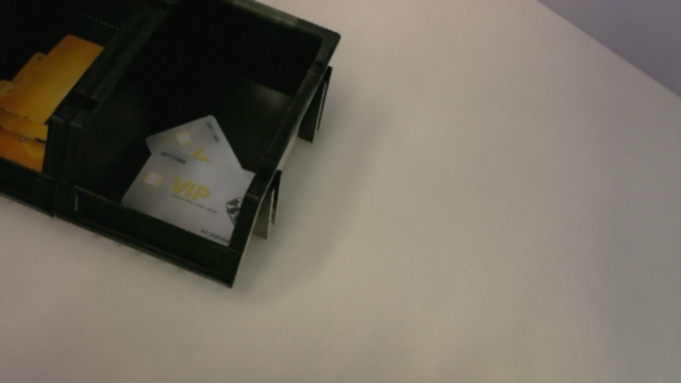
depth reading for the gold card @ column 37, row 128 (cm): 38.0
shallower of pixel column 48, row 142 and the silver card @ column 195, row 133: pixel column 48, row 142
the black bin @ column 242, row 52 distance from viewpoint (cm): 41.6
pixel column 409, row 168 z-depth (cm): 43.0
pixel column 439, row 301 depth from viewpoint (cm): 38.3
pixel column 59, row 176 distance to camera (cm): 32.5
